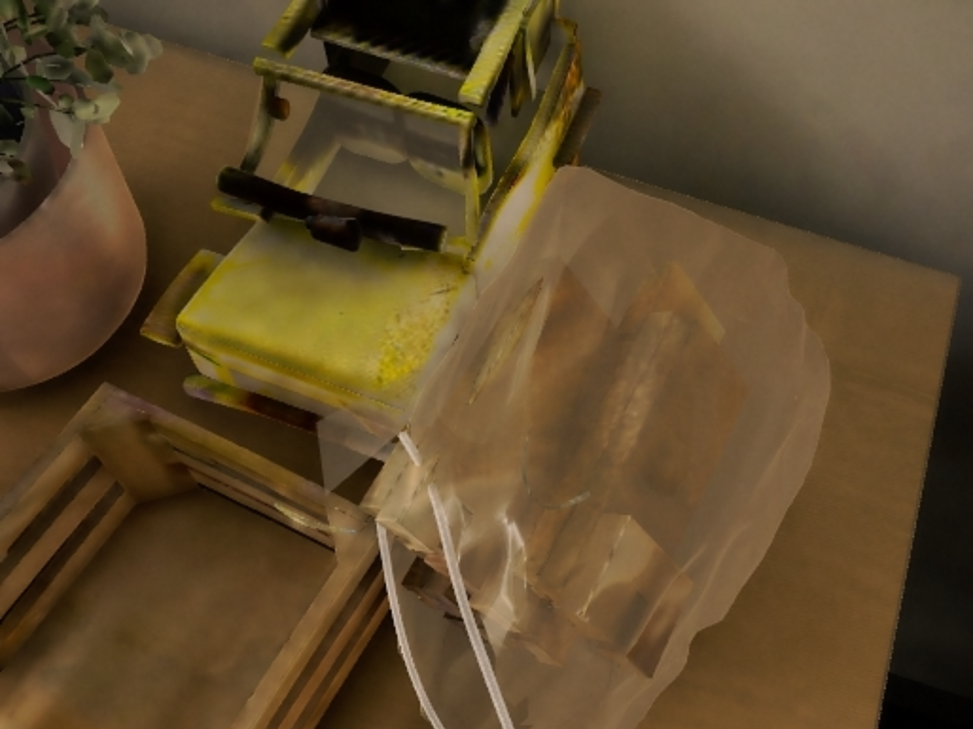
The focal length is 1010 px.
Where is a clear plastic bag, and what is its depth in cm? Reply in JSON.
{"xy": [521, 548], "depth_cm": 28.6}
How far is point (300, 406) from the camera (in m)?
0.371
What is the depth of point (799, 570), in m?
0.394
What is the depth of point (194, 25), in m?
0.514
